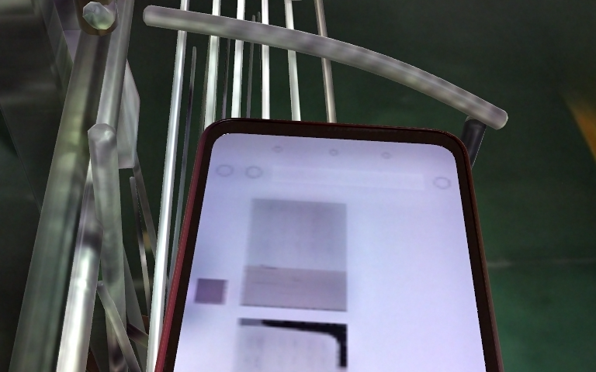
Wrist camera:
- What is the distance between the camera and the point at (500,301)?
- Somewhere near 4.2 ft.
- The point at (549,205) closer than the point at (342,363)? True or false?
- false
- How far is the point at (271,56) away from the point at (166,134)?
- Around 1.2 ft.
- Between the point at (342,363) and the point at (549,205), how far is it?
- ~4.5 ft
